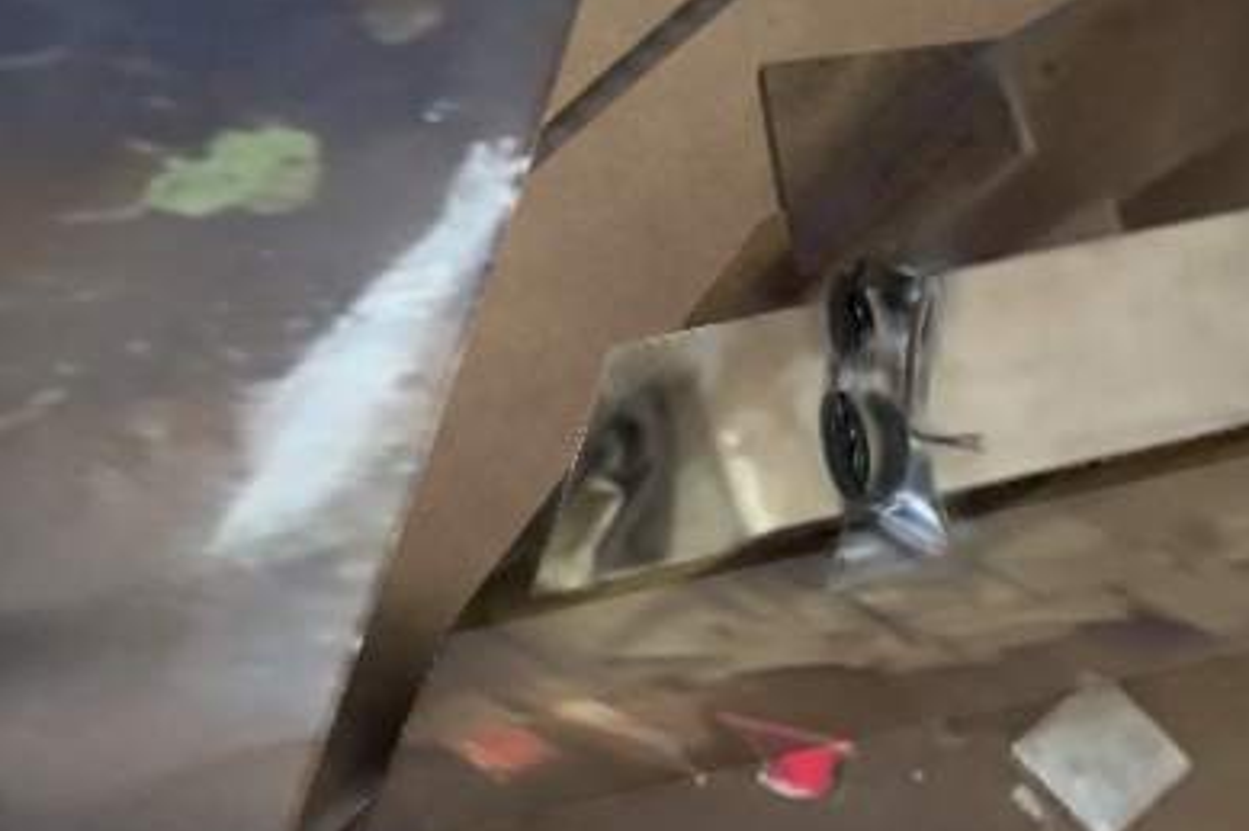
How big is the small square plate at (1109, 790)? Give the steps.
Real span ≈ 7.8 cm
Edge pixels: (1053, 711), (1147, 805)
Apparent span = √((1147 − 1053)² + (805 − 711)²) = 133 px
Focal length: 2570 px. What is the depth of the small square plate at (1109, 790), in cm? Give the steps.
Distance = focal length × real span ÷ apparent span = 2570 × 7.8 ÷ 133 = 150.7 cm
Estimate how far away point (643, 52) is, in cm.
85.2
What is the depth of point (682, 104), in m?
1.697
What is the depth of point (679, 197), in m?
1.672
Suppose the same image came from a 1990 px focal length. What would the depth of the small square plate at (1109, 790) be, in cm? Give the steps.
Distance = focal length × real span ÷ apparent span = 1990 × 7.8 ÷ 133 = 116.7 cm
